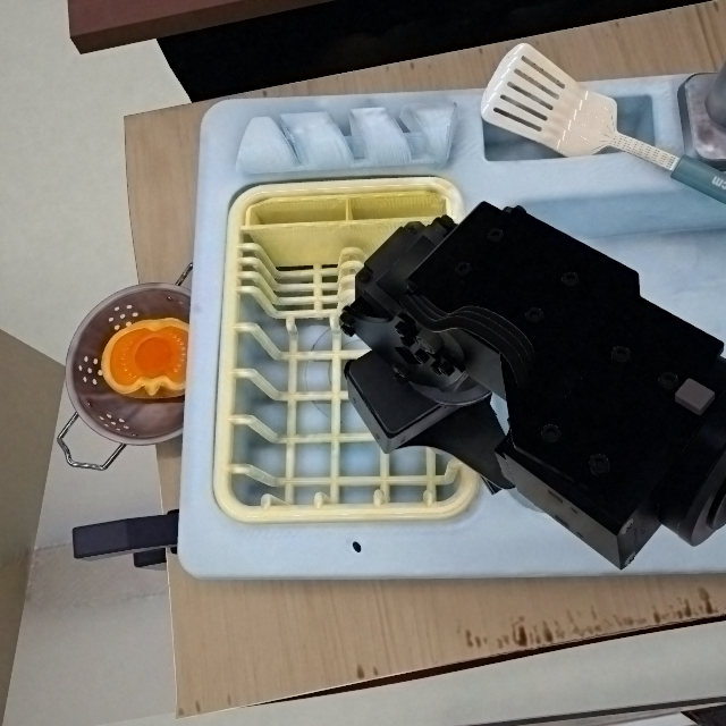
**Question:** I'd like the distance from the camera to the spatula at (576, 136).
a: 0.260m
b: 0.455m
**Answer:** b

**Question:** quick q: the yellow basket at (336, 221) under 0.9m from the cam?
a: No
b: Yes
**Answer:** b

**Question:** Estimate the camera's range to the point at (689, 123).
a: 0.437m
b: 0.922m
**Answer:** a

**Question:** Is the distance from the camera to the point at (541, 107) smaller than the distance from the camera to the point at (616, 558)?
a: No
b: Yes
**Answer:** a

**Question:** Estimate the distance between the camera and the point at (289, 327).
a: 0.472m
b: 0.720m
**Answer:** a

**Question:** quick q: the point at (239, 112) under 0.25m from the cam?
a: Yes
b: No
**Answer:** b

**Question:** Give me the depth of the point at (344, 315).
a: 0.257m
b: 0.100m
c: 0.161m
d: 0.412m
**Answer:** a

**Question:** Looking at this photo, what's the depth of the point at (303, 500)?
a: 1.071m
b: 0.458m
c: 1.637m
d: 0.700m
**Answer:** b

